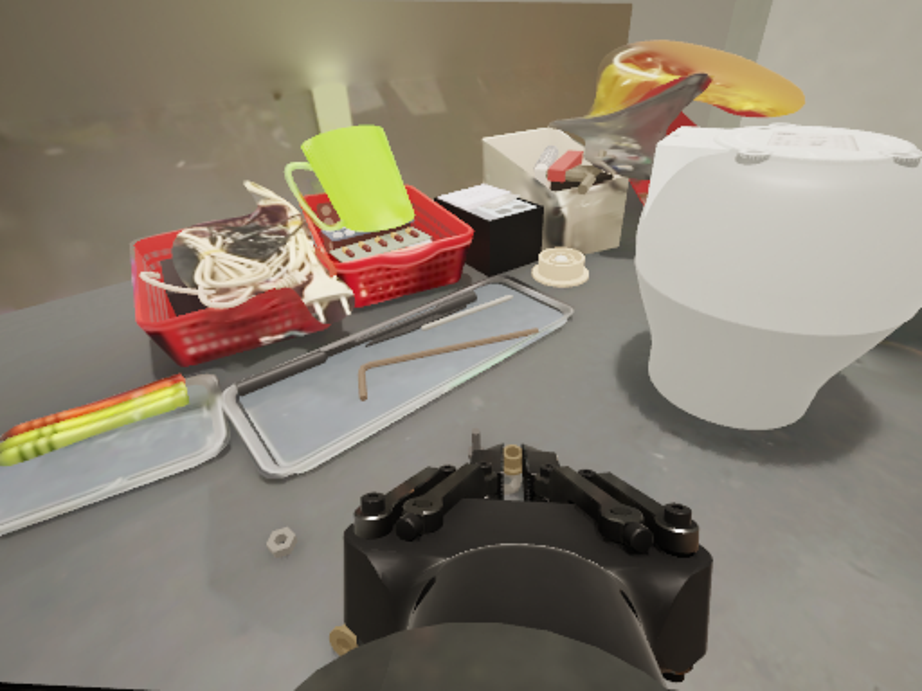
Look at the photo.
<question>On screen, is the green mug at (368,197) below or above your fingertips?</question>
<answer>Above.</answer>
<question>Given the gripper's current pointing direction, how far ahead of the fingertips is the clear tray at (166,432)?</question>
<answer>About 2.7 cm.</answer>
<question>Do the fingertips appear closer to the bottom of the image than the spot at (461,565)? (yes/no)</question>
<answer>No.</answer>
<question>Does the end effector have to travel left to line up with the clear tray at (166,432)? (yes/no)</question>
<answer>Yes.</answer>
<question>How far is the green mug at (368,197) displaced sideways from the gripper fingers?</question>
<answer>Left: 13.1 cm.</answer>
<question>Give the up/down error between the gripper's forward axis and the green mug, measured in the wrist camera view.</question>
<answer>Up: 17.2 cm.</answer>
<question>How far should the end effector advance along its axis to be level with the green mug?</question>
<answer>About 20.5 cm.</answer>
